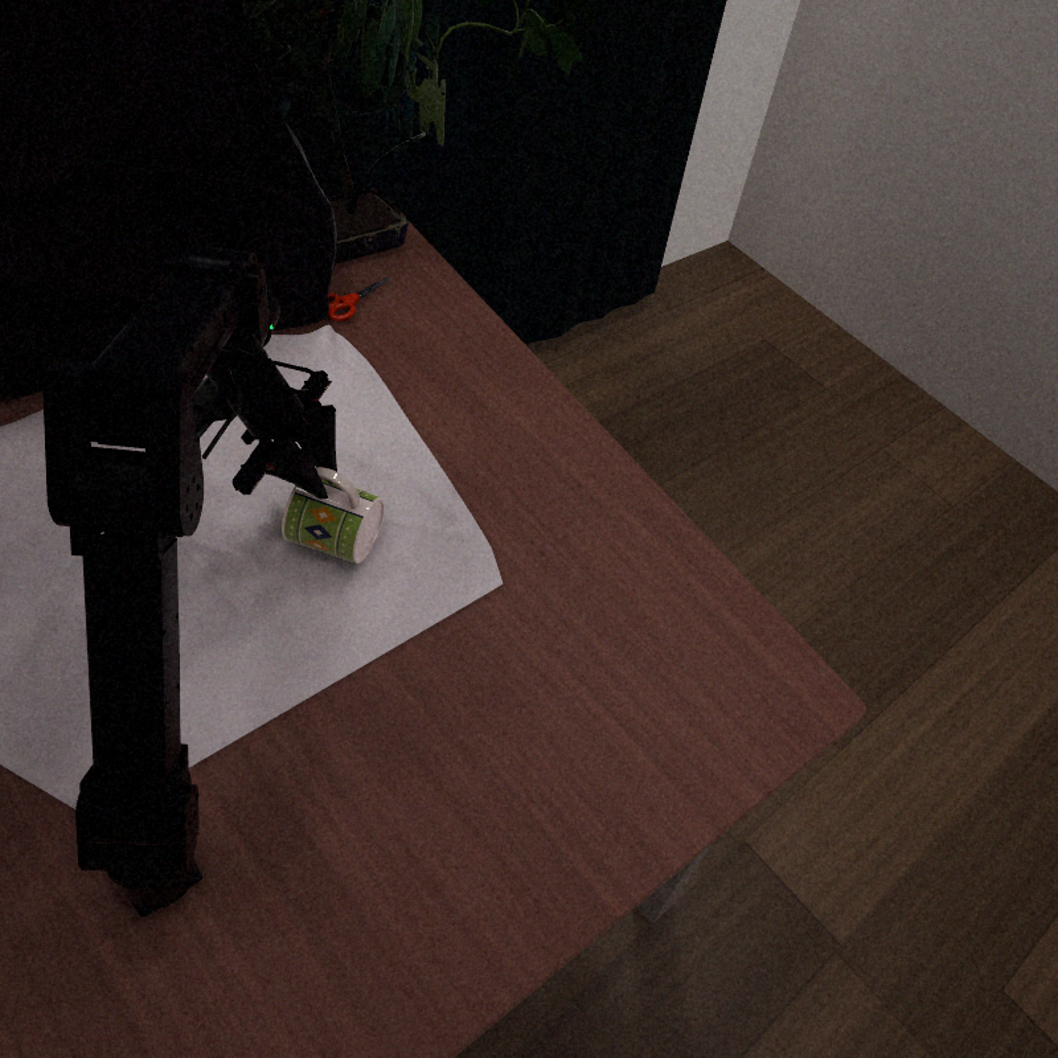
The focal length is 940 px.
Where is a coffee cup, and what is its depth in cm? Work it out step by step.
Position in the image: (347, 538)
Edge pixels: (288, 498), (380, 528)
Size in the image = √((380 - 288)² + (528 - 498)²) = 97 px
Actual size ≈ 11.1 cm
Depth = focal length × actual size / size in the image = 940 × 11.1 / 97 = 107.6 cm
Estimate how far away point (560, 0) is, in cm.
156.2
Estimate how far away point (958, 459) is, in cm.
252.8
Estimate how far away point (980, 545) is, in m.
2.336
